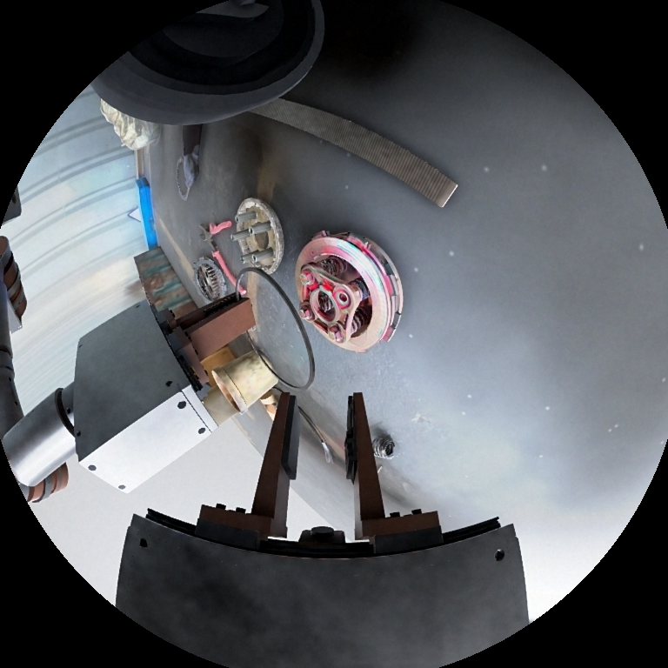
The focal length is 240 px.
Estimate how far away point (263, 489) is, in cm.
7.5
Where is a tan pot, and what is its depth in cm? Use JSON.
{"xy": [254, 374], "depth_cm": 44.6}
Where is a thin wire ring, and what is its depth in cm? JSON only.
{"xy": [307, 342], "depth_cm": 13.3}
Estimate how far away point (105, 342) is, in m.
0.129
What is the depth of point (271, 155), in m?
0.213
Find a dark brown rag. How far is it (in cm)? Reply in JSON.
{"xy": [191, 160], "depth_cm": 31.5}
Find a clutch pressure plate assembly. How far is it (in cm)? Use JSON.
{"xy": [364, 276], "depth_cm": 17.3}
